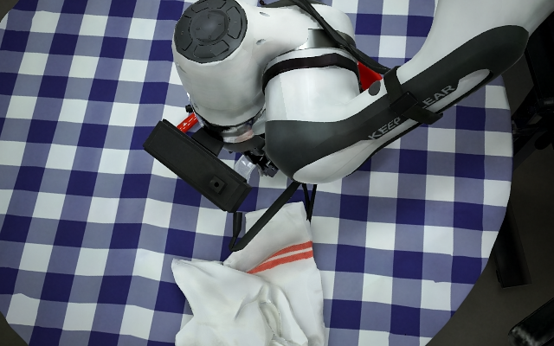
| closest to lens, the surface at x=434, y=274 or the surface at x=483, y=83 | The surface at x=483, y=83. |
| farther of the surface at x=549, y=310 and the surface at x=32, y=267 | The surface at x=32, y=267. |
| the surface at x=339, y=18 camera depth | 62.3 centimetres. |
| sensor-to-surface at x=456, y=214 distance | 98.7 centimetres. |
